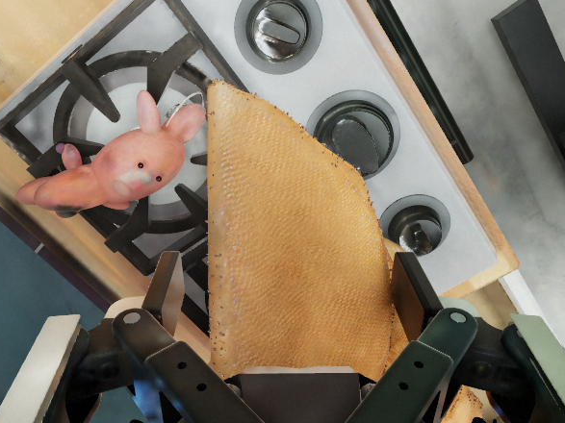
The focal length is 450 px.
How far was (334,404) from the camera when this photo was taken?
112 mm

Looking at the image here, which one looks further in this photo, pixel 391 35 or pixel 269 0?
pixel 391 35

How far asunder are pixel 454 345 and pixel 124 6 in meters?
0.234

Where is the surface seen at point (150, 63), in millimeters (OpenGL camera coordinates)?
(-72, 81, -239)

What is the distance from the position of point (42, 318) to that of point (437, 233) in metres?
0.247

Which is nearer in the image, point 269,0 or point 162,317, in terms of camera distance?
point 162,317

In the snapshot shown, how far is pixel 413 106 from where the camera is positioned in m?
0.290

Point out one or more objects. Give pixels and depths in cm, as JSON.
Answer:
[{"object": "stove knob", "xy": [288, 16], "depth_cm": 23.4}]

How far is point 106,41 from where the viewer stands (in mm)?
248

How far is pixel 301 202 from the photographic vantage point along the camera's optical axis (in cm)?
17.0

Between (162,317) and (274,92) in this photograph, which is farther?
(274,92)

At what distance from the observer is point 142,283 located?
344 millimetres

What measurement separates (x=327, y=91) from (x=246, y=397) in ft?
0.654

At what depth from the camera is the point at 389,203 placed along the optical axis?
0.305 metres

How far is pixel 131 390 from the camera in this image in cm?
13.8

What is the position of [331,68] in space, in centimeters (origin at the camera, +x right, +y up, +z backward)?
(2.9, 8.4, -26.3)

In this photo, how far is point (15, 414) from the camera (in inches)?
4.00

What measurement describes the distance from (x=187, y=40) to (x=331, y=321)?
163 mm
